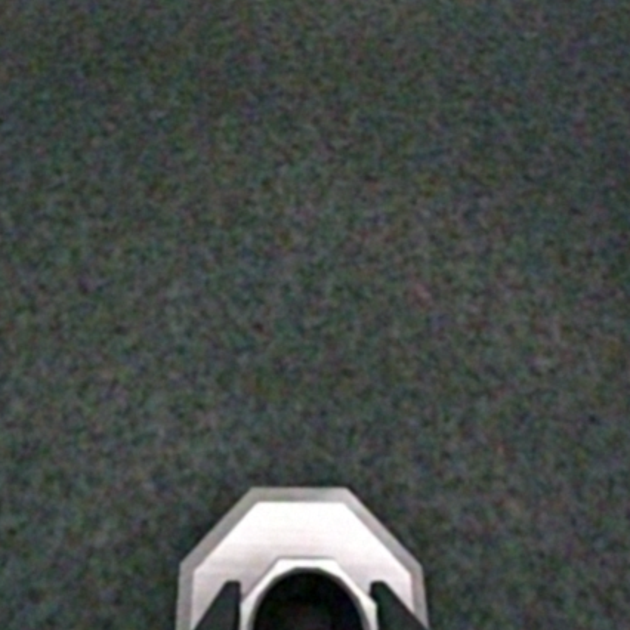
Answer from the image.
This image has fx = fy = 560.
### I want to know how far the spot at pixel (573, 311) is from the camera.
The spot at pixel (573, 311) sits about 6.3 inches away.

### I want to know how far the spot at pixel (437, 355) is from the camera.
The spot at pixel (437, 355) sits about 6.0 inches away.

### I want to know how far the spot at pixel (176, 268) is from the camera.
The spot at pixel (176, 268) sits about 6.1 inches away.

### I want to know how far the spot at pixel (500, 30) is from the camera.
The spot at pixel (500, 30) sits about 7.8 inches away.

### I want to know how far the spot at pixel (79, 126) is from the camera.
The spot at pixel (79, 126) sits about 6.7 inches away.

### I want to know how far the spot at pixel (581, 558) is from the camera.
The spot at pixel (581, 558) sits about 5.5 inches away.

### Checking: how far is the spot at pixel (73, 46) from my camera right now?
7.1 inches or so.

